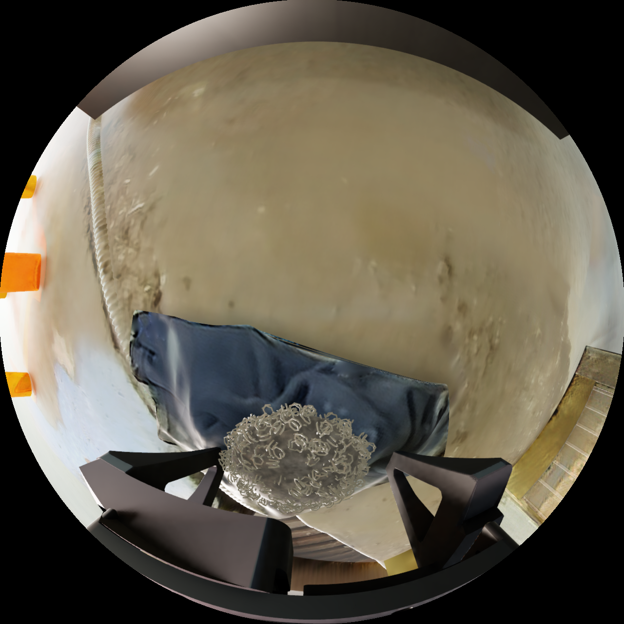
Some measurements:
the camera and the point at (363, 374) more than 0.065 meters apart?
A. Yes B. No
A.
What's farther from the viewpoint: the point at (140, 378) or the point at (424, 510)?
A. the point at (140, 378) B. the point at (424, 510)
A.
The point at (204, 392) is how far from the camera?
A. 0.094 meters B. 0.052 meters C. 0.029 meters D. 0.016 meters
A.
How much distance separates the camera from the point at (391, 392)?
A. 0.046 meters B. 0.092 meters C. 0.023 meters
B.
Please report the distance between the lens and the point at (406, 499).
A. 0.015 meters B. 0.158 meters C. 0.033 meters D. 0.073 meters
D.
